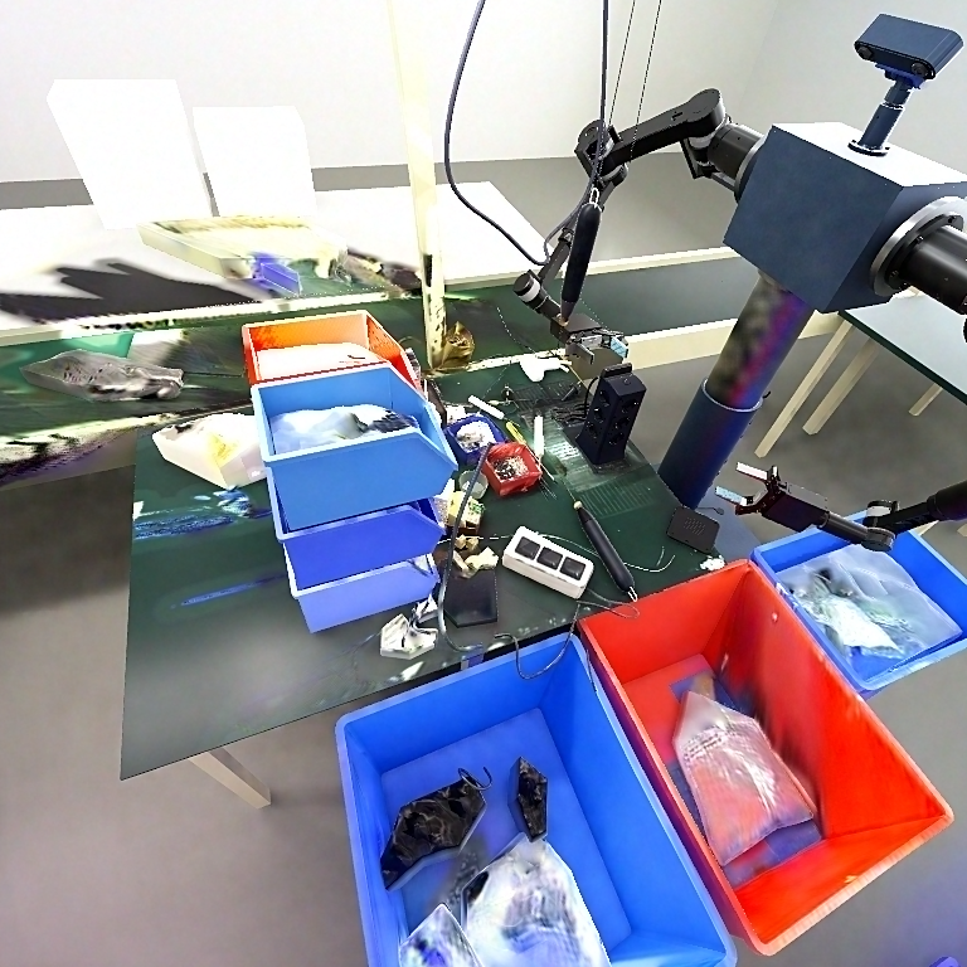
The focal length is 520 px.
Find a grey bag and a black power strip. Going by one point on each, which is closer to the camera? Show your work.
Grey bag: pixel (84, 373), depth: about 128.2 cm
Black power strip: pixel (620, 406), depth: about 114.6 cm
Compare the depths: 114.6 < 128.2
Closer to the camera: black power strip
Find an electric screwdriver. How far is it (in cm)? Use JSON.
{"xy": [576, 258], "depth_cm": 91.1}
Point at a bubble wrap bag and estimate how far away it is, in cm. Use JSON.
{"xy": [746, 800], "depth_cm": 112.8}
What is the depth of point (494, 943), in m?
0.867
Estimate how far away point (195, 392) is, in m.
1.355
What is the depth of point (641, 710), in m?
1.287
